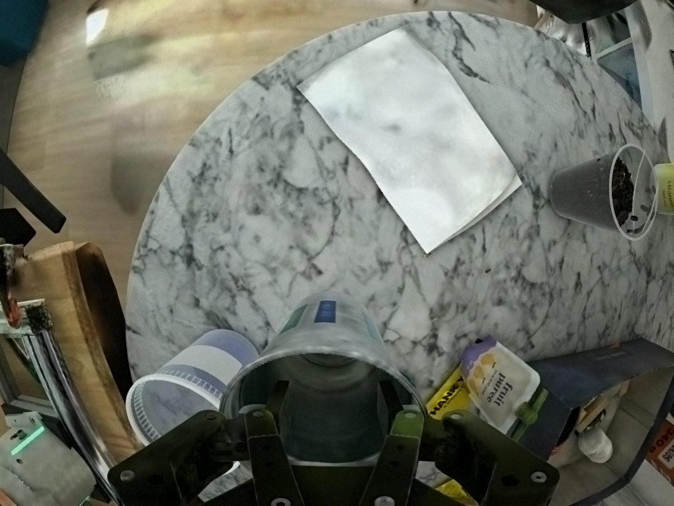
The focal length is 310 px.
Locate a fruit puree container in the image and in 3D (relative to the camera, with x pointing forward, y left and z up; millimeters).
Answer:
(487, 374), at (299, -165, -133)

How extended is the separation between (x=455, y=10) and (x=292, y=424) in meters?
1.42

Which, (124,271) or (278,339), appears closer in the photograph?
(278,339)

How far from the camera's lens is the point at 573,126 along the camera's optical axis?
0.30 meters

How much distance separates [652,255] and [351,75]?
549mm

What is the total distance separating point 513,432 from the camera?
0.785ft

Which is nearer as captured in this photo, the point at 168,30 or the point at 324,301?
the point at 324,301

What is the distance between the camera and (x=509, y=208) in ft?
1.06

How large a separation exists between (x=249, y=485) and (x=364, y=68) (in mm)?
353

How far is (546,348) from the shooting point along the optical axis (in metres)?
0.35

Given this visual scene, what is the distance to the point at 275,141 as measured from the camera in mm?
312

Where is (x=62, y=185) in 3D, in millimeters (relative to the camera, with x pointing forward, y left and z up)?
(1036, 1279, 314)

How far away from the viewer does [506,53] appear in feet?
0.96

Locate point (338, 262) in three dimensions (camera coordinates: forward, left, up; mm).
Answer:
(333, -1, -11)

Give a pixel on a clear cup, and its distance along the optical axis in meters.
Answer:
[589, 188], 0.234 meters

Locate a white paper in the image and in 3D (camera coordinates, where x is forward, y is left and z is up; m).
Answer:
[431, 169], at (0.312, -0.100, 0.088)

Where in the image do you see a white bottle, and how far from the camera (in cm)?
[601,446], 32.9 cm

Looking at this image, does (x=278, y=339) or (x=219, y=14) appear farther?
(x=219, y=14)

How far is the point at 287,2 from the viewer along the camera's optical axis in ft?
3.06

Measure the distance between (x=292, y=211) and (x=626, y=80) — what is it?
1.15 m

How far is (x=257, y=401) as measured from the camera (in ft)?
0.53
